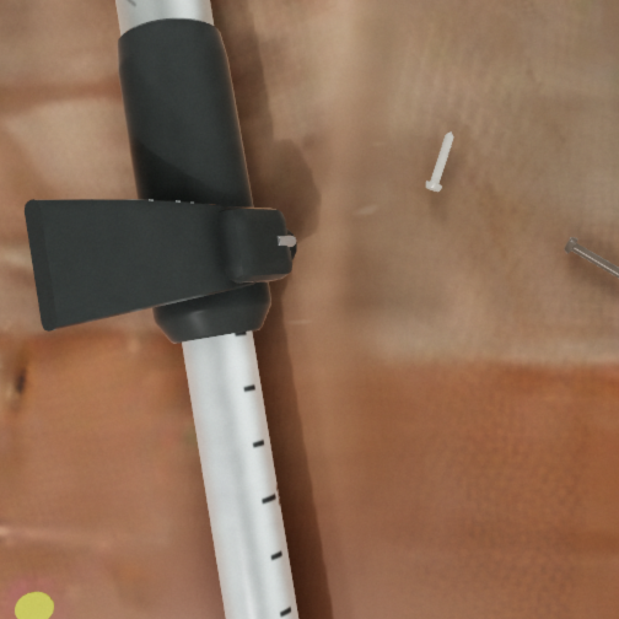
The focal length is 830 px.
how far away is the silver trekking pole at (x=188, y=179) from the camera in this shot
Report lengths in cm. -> The silver trekking pole at (x=188, y=179) sits about 15.6 centimetres away.
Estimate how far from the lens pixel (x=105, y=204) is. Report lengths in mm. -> It's about 142 millimetres away.
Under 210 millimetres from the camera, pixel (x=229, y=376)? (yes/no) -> Yes
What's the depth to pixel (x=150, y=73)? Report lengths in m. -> Roughly 0.158 metres from the viewpoint.
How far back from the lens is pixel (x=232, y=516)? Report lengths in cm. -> 15.9 centimetres or so.
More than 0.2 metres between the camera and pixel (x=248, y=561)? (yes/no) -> No
